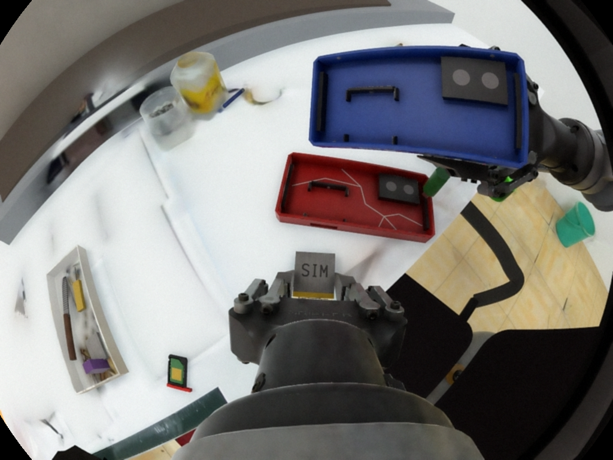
The file seen at 69,344 — depth?
Answer: roughly 17.6 centimeters
How far from the camera would you say the red phone case seen at 321,205 is?
Answer: roughly 26.6 centimeters
What's the depth to the cup seen at 166,116?
Answer: roughly 29.2 centimeters
depth from camera for the green bucket seen at 578,222
Answer: roughly 85.0 centimeters
Need depth of the bottle seen at 208,93 from the camera.
Answer: roughly 29.4 centimeters
